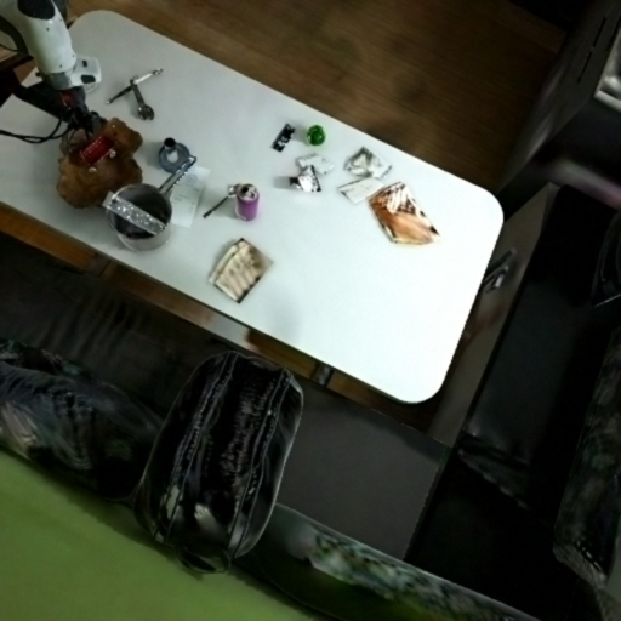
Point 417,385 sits 148 centimetres from the camera.
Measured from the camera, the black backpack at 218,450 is 120 centimetres away.
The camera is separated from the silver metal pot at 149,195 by 147 centimetres.
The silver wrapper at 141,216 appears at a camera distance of 144 centimetres.
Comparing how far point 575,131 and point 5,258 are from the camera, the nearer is point 5,258.
